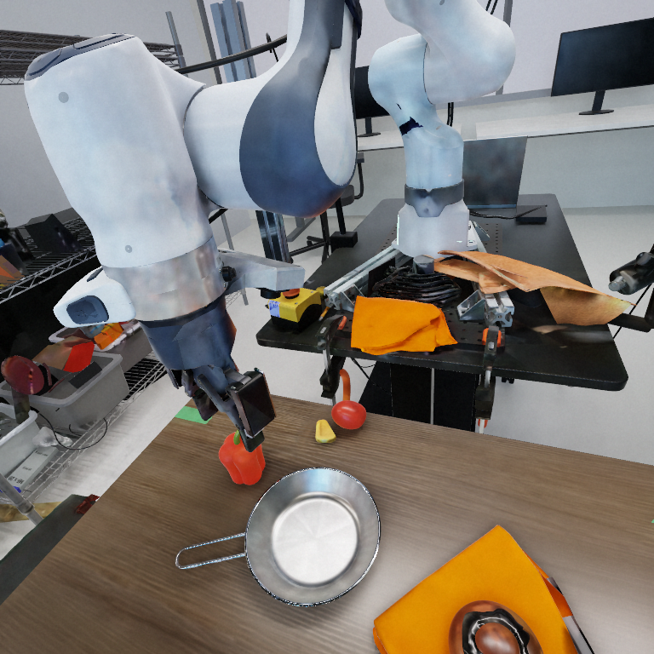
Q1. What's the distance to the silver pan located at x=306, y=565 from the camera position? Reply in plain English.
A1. Somewhere near 36.4 centimetres.

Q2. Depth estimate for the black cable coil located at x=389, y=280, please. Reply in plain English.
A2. 70.9 centimetres, roughly.

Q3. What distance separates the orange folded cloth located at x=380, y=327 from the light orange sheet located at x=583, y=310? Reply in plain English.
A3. ~32.8 centimetres

